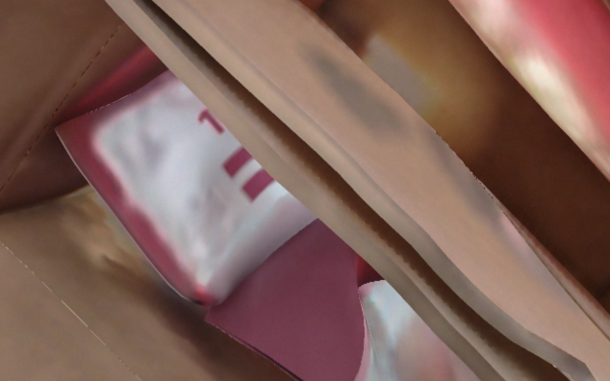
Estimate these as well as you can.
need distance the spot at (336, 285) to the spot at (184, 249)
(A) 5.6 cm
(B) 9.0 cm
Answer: A
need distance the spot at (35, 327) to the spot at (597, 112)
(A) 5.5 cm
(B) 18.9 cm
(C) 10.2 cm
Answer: B
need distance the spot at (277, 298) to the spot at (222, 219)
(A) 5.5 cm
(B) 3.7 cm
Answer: B
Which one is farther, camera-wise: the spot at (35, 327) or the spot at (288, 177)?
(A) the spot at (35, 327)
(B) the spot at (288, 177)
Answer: A
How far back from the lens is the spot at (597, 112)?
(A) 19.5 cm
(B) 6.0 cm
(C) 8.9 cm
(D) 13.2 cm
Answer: A
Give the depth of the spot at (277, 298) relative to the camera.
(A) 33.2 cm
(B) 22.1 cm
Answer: B
